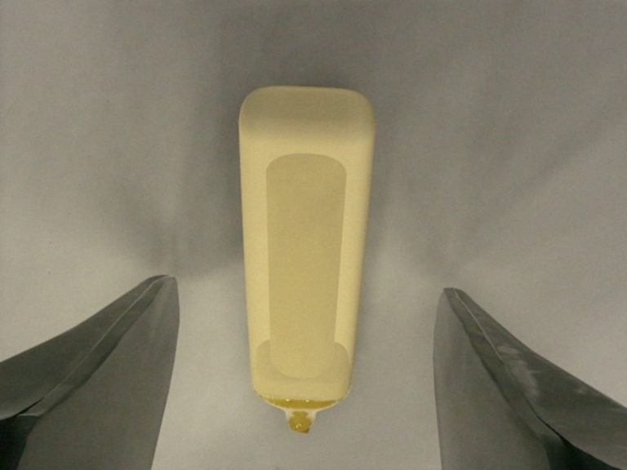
- Ignoring left-right and up-down, how far ahead of the fingers along the approach axis is the spot at x=146, y=14? (Unit: millimetres) Number only.
= 14
- Along the tool's pointing axis, how far past the tip is the spot at x=591, y=164? (Unit: millimetres) Number only.
= 12
- To center the gripper on the spot at x=399, y=334, go left or right?
= right
- How far should I advance the hand so its fingertips are level with the spot at x=399, y=334? (Unit: millimetres) Number only.
= 7
